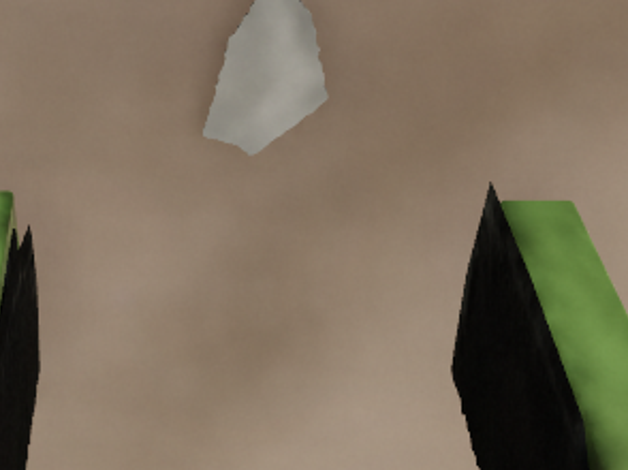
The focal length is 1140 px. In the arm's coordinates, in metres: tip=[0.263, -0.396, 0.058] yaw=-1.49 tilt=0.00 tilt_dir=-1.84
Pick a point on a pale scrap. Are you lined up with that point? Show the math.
Pale scrap: at (263, 52)
Going straight down, the gripper lands at: (235, 113)
Gap right in the image: about 0.003 m
Gap up in the image: about 0.009 m
Image right, in the arm's axes = (cos(yaw), sin(yaw)) = (cos(-1.49), sin(-1.49)) = (0.081, -0.997)
Image up, in the arm's axes = (-sin(yaw), cos(yaw)) = (0.997, 0.081)
Move = gap right * image right + gap up * image up = 0.003 * (0.081, -0.997) + 0.009 * (0.997, 0.081) = (0.009, -0.002) m
Goal = tip + move = (0.263, -0.396) + (0.009, -0.002) = (0.272, -0.398) m
Length of the move = sqrt(0.009^2 + (-0.002)^2) = 0.009 m
Lined up (within 0.02 m)? 0.009 < 0.02, so yes
